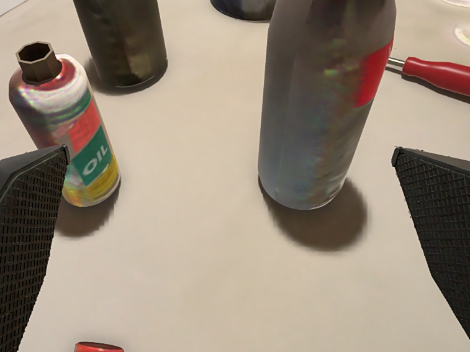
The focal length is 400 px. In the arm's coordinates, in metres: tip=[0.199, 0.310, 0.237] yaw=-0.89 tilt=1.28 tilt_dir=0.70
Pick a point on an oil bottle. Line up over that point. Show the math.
Oil bottle: at (58, 92)
Spot straight below the gripper: (226, 340)
Offset right in the image ≈ -0.086 m
Offset up in the image ≈ 0.098 m
Image right, in the arm's axes = (cos(yaw), sin(yaw)) = (cos(-0.89), sin(-0.89)) = (0.629, -0.777)
Image up, in the arm's axes = (-sin(yaw), cos(yaw)) = (0.777, 0.629)
Move = offset right × image right + offset up × image up = -0.086 × (0.629, -0.777) + 0.098 × (0.777, 0.629) = (0.022, 0.128) m
Target = tip + move = (0.199, 0.310) + (0.022, 0.128) = (0.221, 0.438) m
Distance to move = √(0.022² + 0.128²) = 0.130 m
Lined up before moving (within 0.02 m)? 0.130 ≥ 0.02, so no
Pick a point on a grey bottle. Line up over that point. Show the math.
Grey bottle: at (329, 77)
Spot straight below the gripper: (226, 340)
Offset right in the image ≈ 0.053 m
Offset up in the image ≈ 0.081 m
Image right, in the arm's axes = (cos(yaw), sin(yaw)) = (cos(-0.89), sin(-0.89)) = (0.629, -0.777)
Image up, in the arm's axes = (-sin(yaw), cos(yaw)) = (0.777, 0.629)
Move = offset right × image right + offset up × image up = 0.053 × (0.629, -0.777) + 0.081 × (0.777, 0.629) = (0.096, 0.010) m
Target = tip + move = (0.199, 0.310) + (0.096, 0.010) = (0.295, 0.320) m
Distance to move = √(0.096² + 0.010²) = 0.097 m
Lined up before moving (within 0.02 m)? 0.097 ≥ 0.02, so no
